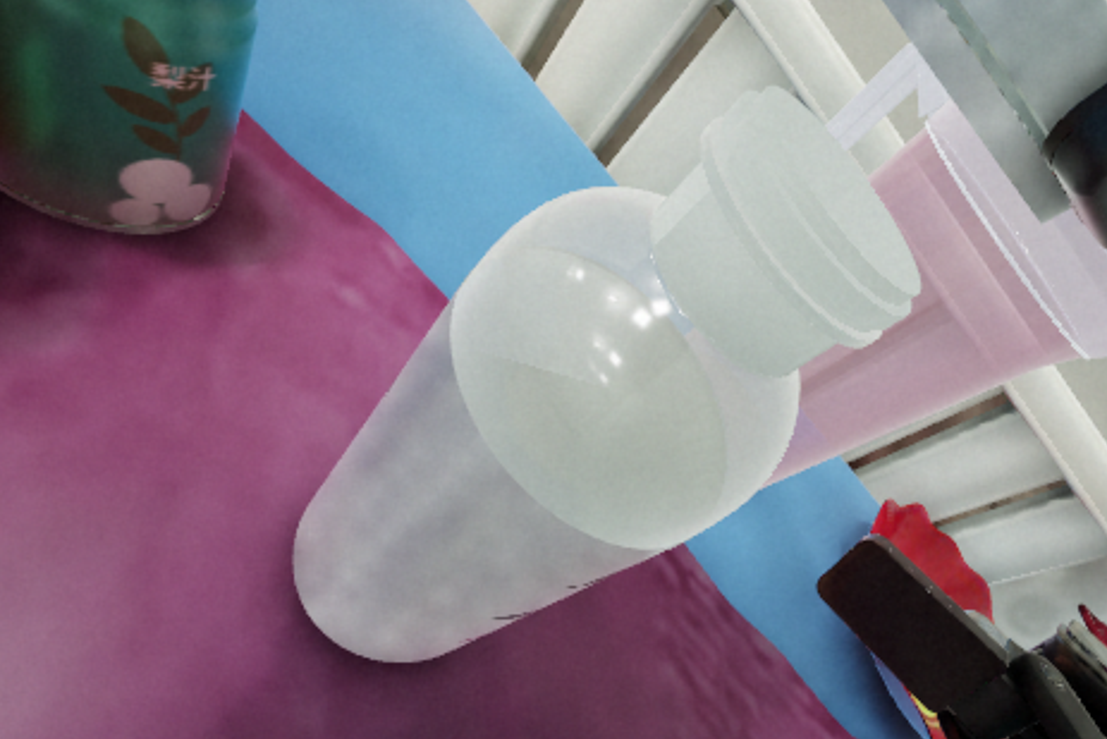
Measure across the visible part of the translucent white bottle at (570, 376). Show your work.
Real size ≈ 5.7 cm
Opposite edges: (468, 274), (716, 522)
Size in pixels = √((716 − 468)² + (522 − 274)²) = 351 px
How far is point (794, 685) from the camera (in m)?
0.287
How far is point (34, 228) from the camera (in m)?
0.160
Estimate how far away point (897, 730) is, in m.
0.332
